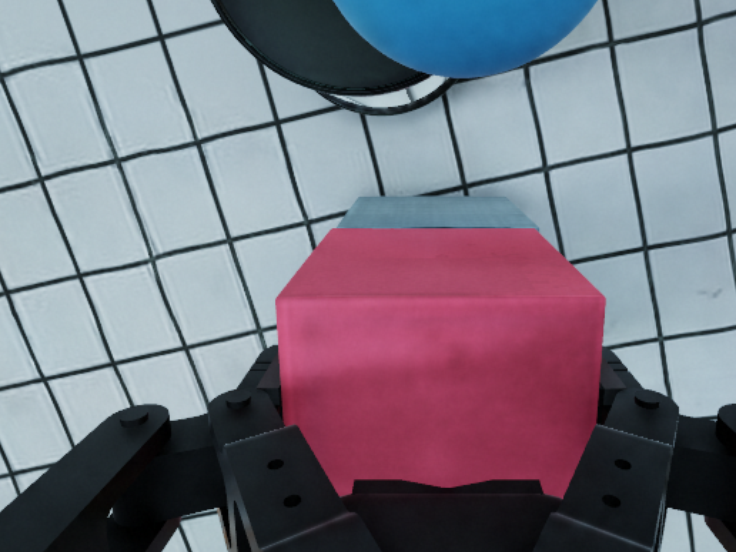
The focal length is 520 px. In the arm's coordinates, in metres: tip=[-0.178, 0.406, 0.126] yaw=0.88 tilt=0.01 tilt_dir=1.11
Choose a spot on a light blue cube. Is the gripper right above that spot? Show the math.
Light blue cube: pixel (432, 211)
Going straight down, the gripper lands at: (433, 315)
Gap right in the picture ≈ 0.000 m
Gap up in the picture ≈ 0.033 m
Picture right, in the arm's axes = (cos(yaw), sin(yaw)) = (cos(0.88), sin(0.88)) = (0.637, 0.771)
Picture up, in the arm's axes = (-sin(yaw), cos(yaw)) = (-0.771, 0.637)
Move = gap right × picture right + gap up × picture up = 0.000 × (0.637, 0.771) + 0.033 × (-0.771, 0.637) = (-0.025, 0.021) m
New position = tip + move = (-0.178, 0.406) + (-0.025, 0.021) = (-0.203, 0.427) m
Length of the move = √((-0.025)² + 0.021²) = 0.033 m
Lined up (within 0.02 m)? 0.033 ≥ 0.02, so no
